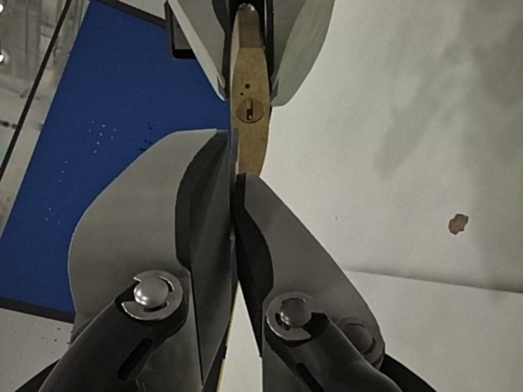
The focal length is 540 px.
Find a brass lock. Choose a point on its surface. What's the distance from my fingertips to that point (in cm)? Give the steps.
Where the fingertips would meet: at (235, 183), depth ~ 13.3 cm
Brass lock: at (249, 63), depth ~ 15.3 cm
Forward = object depth - fingertip depth = 15.3 - 13.3 = 2.0 cm
Right of the fingertips ~ 0.3 cm
Down from the fingertips ~ -3.5 cm
Distance = sqrt(forward**2 + right**2 + down**2) = sqrt(2.0**2 + 0.3**2 + (-3.5)**2) = 4.0 cm
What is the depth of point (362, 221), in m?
0.386
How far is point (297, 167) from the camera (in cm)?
54.7
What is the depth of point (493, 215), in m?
0.265
